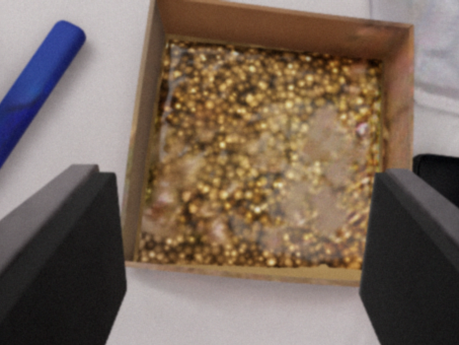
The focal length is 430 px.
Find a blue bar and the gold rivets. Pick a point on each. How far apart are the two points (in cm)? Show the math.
Blue bar: at (71, 42), depth ~ 25.5 cm
Gold rivets: at (299, 123), depth ~ 26.4 cm
Offset in the image plane ~ 14.2 cm
Depth offset = 26.4 - 25.5 = 0.9 cm
Distance = sqrt(offset in the image plane**2 + depth offset**2) = sqrt(14.2**2 + 0.9**2) = 14.2 cm
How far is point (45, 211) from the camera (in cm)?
5.3
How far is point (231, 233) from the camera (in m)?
0.248
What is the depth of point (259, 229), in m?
0.251
